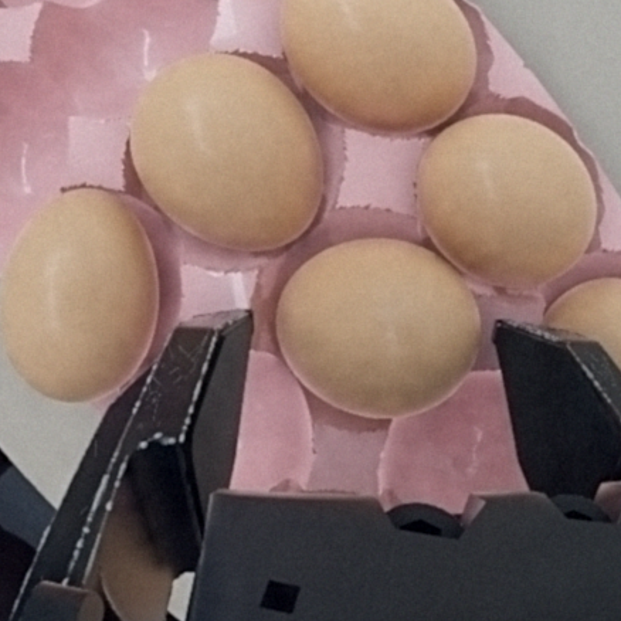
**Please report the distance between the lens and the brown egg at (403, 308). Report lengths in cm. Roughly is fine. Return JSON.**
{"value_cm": 9}

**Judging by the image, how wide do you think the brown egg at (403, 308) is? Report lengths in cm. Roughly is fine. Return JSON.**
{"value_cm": 4}

